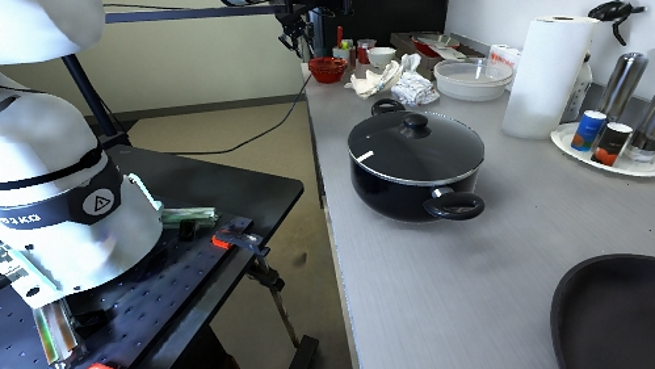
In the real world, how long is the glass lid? 9.5 inches
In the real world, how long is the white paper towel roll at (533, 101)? 11.4 inches
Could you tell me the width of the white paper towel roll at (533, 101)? 5.1 inches
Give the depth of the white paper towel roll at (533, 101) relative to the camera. 26.8 inches
